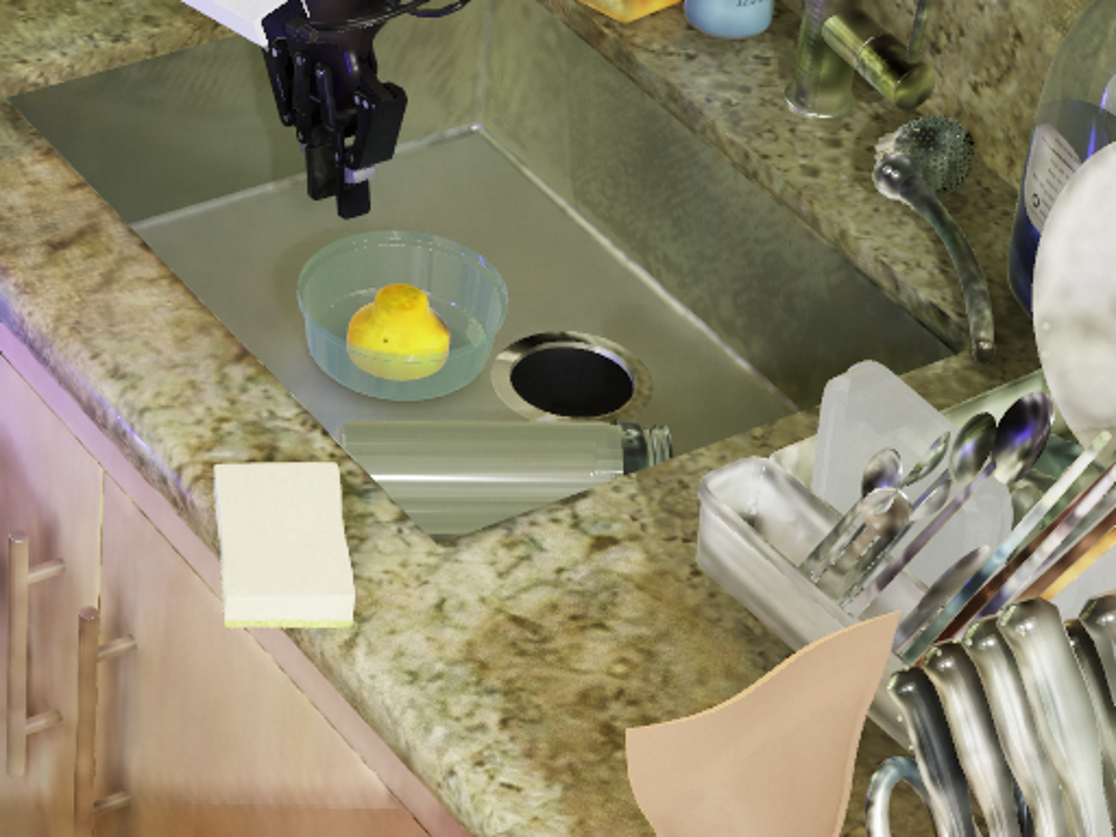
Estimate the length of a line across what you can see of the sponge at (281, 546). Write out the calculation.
True size: about 6.8 cm
Opposite edges: (220, 551), (346, 541)
Size in pixels = sqrt((346 - 220)^2 + (551 - 541)^2) = 126 px
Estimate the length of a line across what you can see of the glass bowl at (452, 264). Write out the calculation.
True size: about 13.2 cm
Opposite edges: (303, 316), (505, 316)
Size in pixels = 505 - 303 = 202 px
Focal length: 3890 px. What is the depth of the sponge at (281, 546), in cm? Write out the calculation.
Depth = focal length * true size / size in pixels = 3890 * 6.8 / 126 = 209.9 cm
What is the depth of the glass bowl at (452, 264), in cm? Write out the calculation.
Depth = focal length * true size / size in pixels = 3890 * 13.2 / 202 = 254.2 cm
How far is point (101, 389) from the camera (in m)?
2.23
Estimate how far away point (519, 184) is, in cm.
269.7
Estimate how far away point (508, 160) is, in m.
2.72
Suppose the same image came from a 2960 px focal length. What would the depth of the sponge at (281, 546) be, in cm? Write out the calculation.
Depth = focal length * true size / size in pixels = 2960 * 6.8 / 126 = 159.7 cm
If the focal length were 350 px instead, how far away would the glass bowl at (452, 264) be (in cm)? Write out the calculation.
Depth = focal length * true size / size in pixels = 350 * 13.2 / 202 = 22.9 cm
